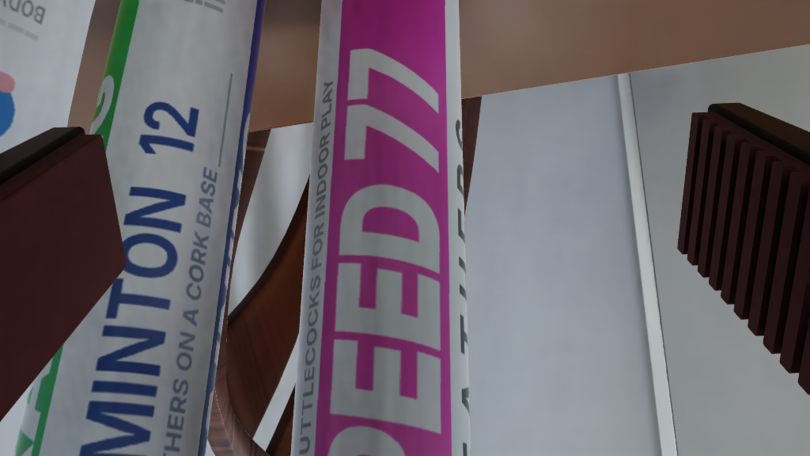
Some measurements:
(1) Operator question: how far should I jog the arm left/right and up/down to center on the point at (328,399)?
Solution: 2.5 cm left, 11.9 cm down
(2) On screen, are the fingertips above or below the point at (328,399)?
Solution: above
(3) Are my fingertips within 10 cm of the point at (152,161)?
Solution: no
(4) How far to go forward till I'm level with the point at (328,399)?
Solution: 10.6 cm
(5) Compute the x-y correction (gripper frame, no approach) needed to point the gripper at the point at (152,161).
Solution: 9.7 cm left, 4.8 cm down
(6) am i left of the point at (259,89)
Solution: no
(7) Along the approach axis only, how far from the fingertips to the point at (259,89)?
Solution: 36.0 cm
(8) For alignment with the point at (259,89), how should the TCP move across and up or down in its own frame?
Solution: 8.9 cm left, 5.7 cm down
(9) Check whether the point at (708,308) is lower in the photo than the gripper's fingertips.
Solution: yes
